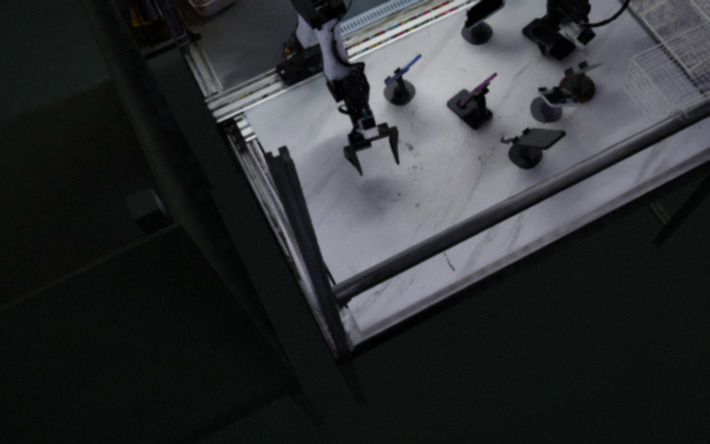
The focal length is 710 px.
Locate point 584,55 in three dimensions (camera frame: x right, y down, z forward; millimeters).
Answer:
(636, -462, 1963)

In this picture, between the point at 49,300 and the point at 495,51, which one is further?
the point at 495,51

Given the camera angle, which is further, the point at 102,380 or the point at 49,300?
the point at 102,380

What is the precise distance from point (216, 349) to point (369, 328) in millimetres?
568

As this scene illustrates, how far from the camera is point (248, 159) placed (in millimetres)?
1961

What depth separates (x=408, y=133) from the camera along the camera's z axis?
6.242 ft

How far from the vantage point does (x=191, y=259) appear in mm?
891

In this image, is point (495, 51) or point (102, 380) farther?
point (495, 51)

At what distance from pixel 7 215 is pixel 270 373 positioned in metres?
0.907

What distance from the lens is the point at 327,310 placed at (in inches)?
53.48

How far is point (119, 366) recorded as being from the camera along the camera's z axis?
42.28 inches

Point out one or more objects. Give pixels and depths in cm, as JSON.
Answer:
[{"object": "round phone stand", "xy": [580, 84], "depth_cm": 188.2}, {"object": "black phone stand", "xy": [474, 105], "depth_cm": 191.2}]

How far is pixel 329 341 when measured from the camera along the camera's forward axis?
5.707 ft

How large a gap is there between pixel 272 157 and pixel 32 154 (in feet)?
4.504

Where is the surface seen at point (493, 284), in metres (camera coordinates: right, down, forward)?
(0.351, 0.159, 1.803)

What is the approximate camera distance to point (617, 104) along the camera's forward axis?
6.213 ft

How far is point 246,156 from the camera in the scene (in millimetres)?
1965

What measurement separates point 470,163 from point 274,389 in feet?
2.496
